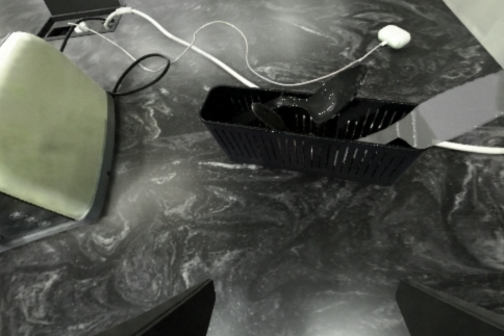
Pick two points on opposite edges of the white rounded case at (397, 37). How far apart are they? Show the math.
Actual size: about 6.2 cm
Endpoints: (378, 33), (409, 40)
Size in the image = sqrt((409 - 378)^2 + (40 - 33)^2) = 32 px
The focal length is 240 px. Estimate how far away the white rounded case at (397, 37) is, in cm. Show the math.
Distance = focal length * actual size / size in the image = 240 * 6.2 / 32 = 46.5 cm
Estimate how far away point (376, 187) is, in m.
0.334
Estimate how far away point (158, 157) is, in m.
0.392
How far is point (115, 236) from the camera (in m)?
0.330
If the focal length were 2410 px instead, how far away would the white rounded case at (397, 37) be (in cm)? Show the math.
Distance = focal length * actual size / size in the image = 2410 * 6.2 / 32 = 466.9 cm
